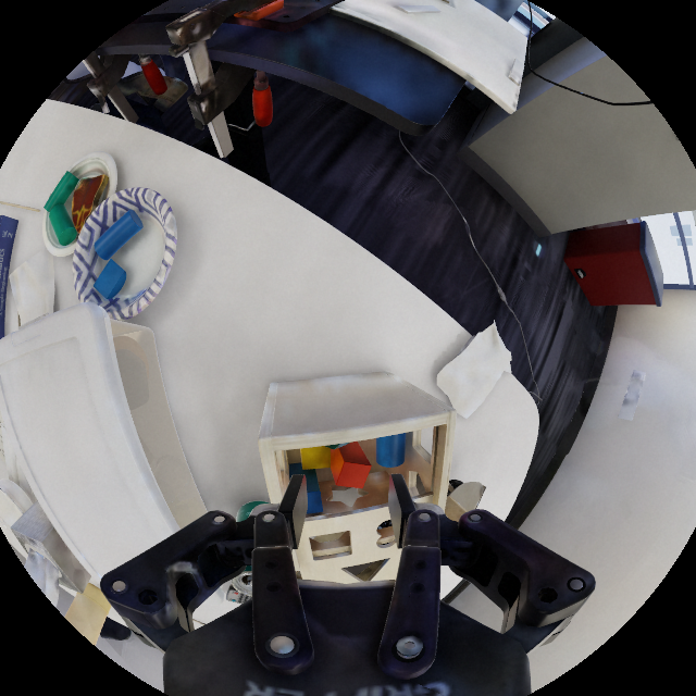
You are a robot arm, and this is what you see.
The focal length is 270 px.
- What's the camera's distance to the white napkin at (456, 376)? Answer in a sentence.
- The z-distance from the camera to the white napkin at (456, 376) is 32.0 centimeters.
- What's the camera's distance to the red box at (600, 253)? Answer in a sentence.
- The z-distance from the camera to the red box at (600, 253) is 103.5 centimeters.
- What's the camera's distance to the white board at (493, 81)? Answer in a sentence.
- The z-distance from the camera to the white board at (493, 81) is 13.8 centimeters.
